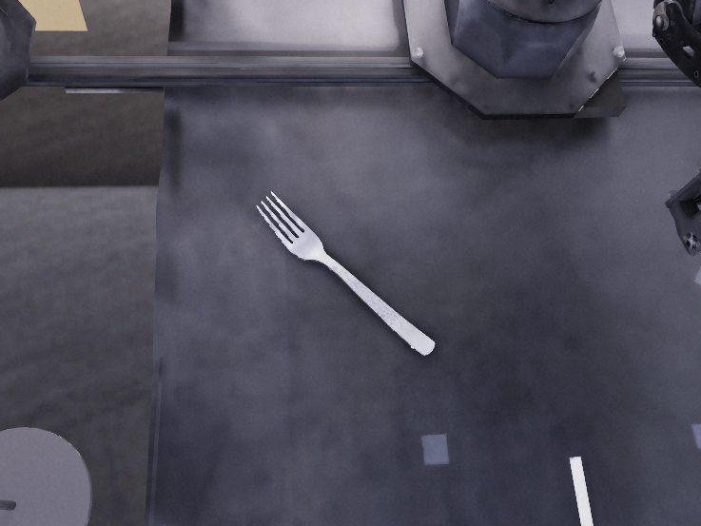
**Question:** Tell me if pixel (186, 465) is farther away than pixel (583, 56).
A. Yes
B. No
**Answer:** B

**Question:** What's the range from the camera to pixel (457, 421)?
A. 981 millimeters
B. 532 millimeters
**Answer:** B

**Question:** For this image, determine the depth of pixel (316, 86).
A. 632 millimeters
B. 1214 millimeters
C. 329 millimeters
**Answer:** A

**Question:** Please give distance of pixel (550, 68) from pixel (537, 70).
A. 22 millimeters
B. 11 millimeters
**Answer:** B

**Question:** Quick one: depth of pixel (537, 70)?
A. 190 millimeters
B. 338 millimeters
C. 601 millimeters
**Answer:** C

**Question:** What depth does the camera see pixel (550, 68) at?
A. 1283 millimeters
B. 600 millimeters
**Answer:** B

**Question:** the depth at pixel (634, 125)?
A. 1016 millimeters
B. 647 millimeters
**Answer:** B

